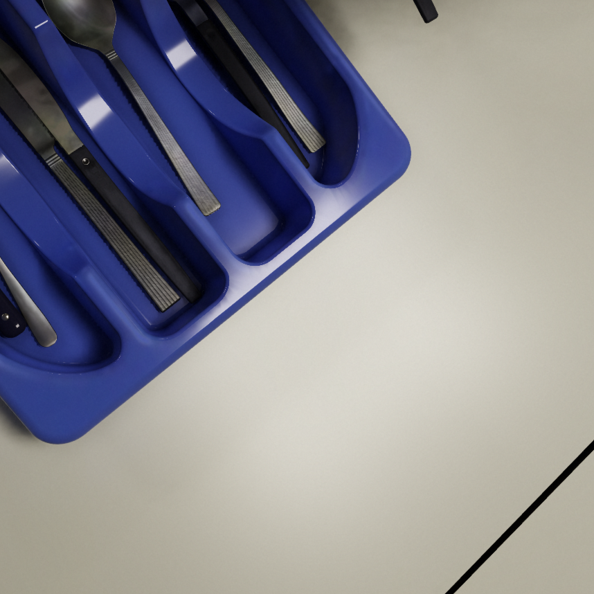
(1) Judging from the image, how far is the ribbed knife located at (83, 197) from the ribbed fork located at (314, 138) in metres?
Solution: Around 0.156 meters.
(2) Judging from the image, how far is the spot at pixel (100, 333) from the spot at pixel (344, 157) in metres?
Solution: Around 0.188 meters.
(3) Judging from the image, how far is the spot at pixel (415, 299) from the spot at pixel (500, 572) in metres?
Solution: Around 0.200 meters.
